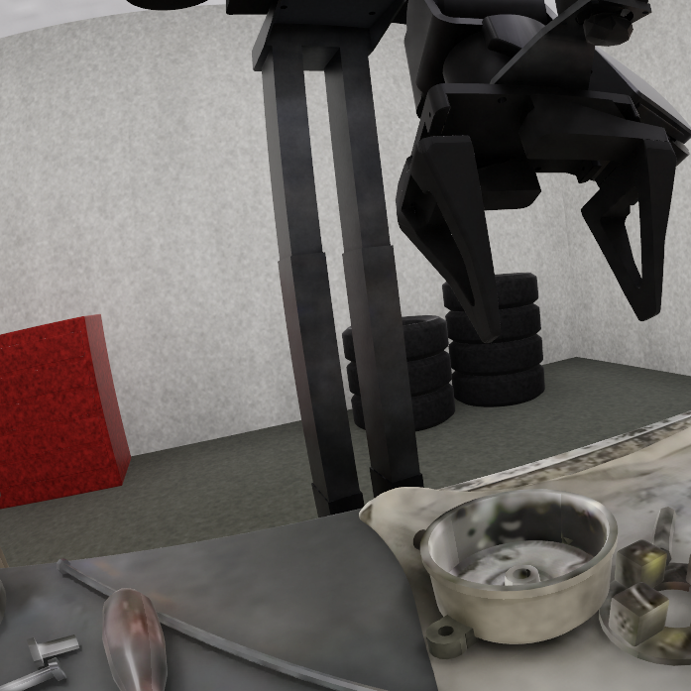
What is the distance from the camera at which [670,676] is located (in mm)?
97

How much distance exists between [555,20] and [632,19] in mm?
28

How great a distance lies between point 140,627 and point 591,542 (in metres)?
0.166

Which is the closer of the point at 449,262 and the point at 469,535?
the point at 469,535

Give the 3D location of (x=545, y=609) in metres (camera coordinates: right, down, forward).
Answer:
(0.057, 0.078, 0.122)

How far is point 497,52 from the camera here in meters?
0.194

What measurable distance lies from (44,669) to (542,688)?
0.567 ft

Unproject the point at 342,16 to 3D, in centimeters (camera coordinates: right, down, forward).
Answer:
(-1.7, -43.9, 56.3)

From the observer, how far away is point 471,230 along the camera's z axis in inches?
6.90

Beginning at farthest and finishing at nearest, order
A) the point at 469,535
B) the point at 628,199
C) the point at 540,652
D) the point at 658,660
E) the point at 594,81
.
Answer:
the point at 594,81 > the point at 628,199 > the point at 469,535 > the point at 540,652 > the point at 658,660

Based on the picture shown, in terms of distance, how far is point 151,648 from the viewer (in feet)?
0.440

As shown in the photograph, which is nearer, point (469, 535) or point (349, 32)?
point (469, 535)

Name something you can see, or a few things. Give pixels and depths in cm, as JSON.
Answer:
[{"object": "grey metal end cap", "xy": [523, 550], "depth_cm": 17.9}, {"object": "small silver screws", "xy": [32, 678], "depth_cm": 12.8}, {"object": "long thin metal rod", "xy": [283, 664], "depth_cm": 13.7}]

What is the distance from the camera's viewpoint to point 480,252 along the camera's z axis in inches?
6.95

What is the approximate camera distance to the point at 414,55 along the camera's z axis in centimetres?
24.1

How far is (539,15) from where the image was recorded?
207 mm

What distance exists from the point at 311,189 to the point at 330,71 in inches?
7.88

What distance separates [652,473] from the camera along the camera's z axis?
8.79 inches
